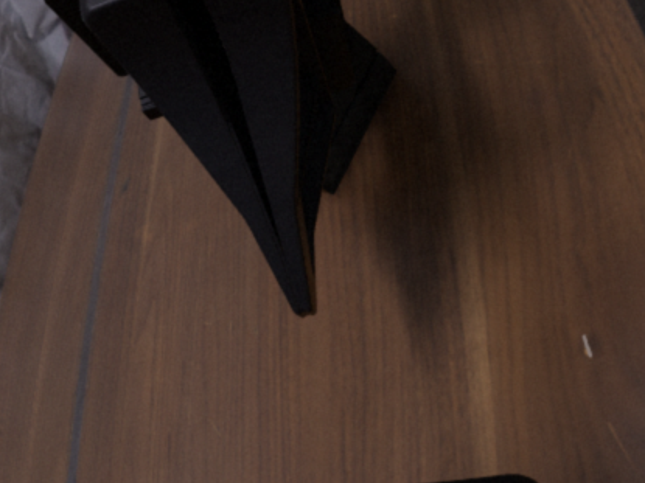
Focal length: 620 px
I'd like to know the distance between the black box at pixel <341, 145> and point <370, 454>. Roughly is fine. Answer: Estimated: 17 cm.
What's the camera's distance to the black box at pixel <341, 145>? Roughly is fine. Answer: That's 35 cm.
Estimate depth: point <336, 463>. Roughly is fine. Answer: The camera is 29 cm from point <336, 463>.
